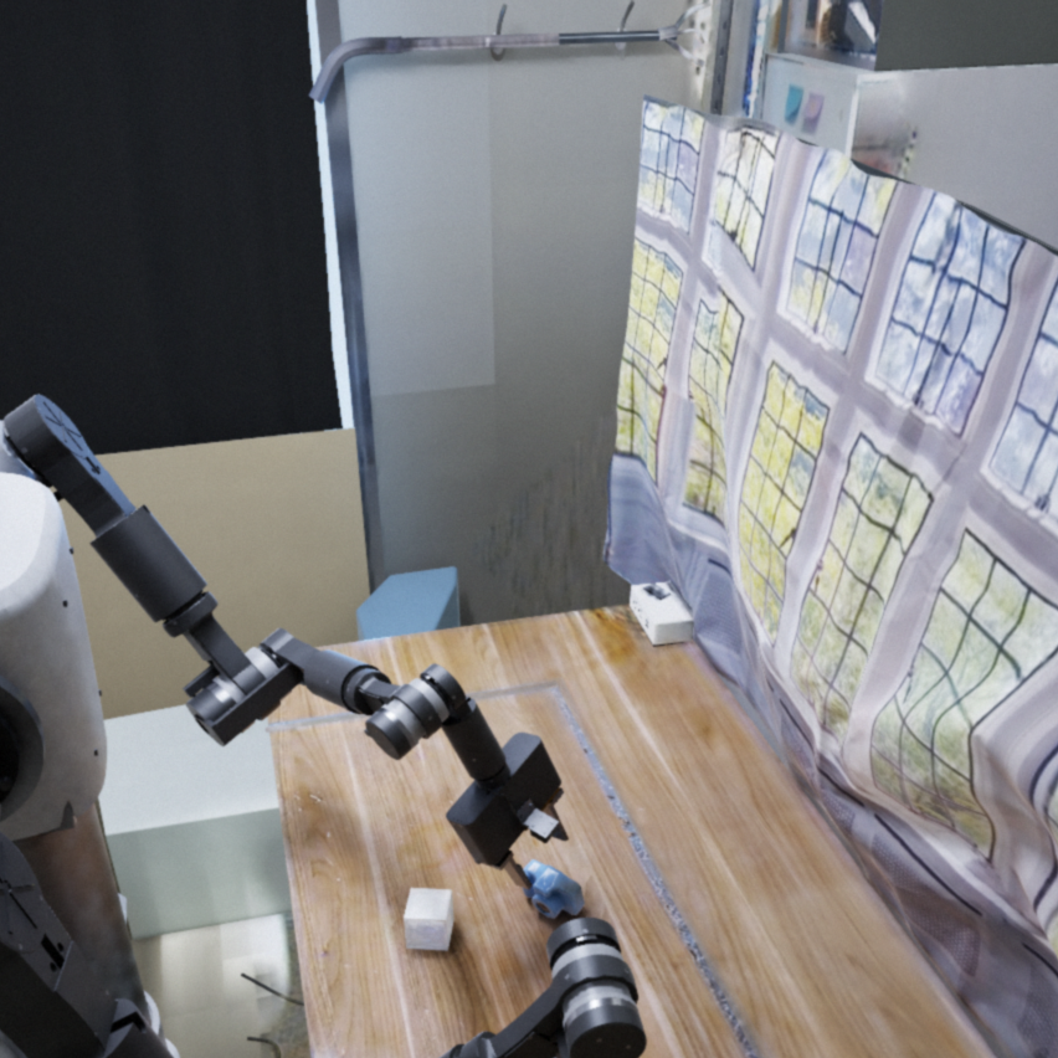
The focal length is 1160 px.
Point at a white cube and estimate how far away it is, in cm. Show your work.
Position in the image: (437, 913)
Edge pixels: (426, 949), (430, 889)
Size in pixels = sqrt((430 - 426)^2 + (949 - 889)^2) = 60 px
Physical size ≈ 7.3 cm
Depth = focal length * physical size / size in pixels = 1160 * 7.3 / 60 = 141.1 cm
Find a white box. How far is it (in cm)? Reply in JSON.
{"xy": [662, 607], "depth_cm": 203.3}
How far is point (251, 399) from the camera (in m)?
2.93
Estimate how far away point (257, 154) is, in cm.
264.3
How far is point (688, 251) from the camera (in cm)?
175.8
